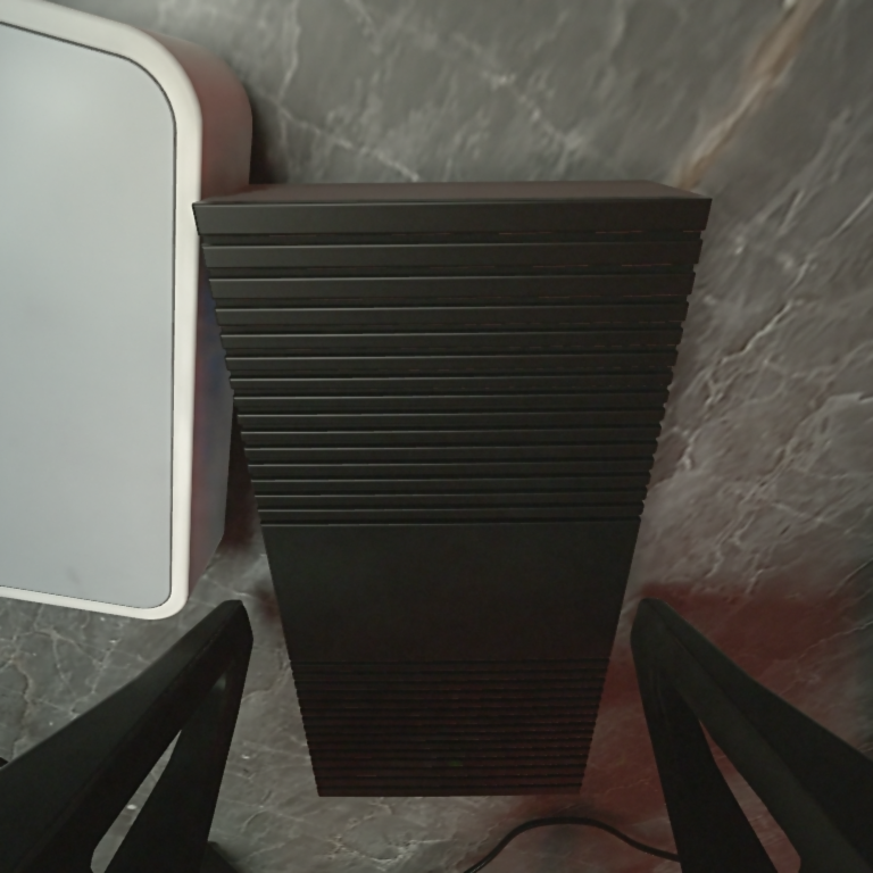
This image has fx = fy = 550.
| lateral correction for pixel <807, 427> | right |
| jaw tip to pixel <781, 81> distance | 12.3 centimeters |
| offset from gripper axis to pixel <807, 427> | right 7.9 centimeters; up 4.7 centimeters |
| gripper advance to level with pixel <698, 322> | 1.1 centimeters |
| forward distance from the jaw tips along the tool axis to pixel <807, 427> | 1.1 centimeters |
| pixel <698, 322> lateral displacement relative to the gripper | right 5.0 centimeters |
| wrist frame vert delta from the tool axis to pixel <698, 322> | up 7.0 centimeters |
